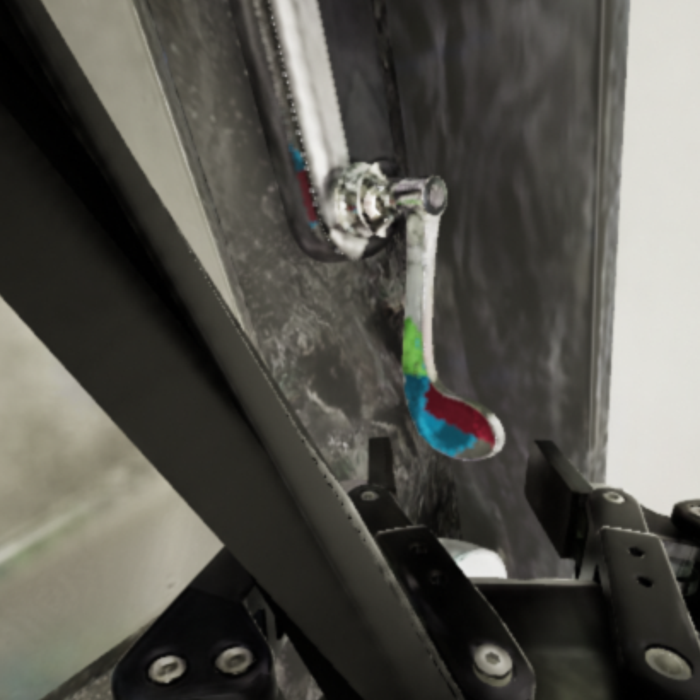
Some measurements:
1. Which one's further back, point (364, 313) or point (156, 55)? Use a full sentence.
Between point (364, 313) and point (156, 55), the more distant from the lens is point (364, 313).
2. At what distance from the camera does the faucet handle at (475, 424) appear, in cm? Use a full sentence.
The faucet handle at (475, 424) lies at roughly 18.5 centimeters from the camera.
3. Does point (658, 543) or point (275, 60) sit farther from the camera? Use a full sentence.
Of point (658, 543) and point (275, 60), the camera is farther from point (275, 60).
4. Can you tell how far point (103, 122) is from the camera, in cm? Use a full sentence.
Along the camera's viewing axis, point (103, 122) is 3.5 centimeters out.
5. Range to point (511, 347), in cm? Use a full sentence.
The picture puts point (511, 347) at a depth of 26.9 centimeters.
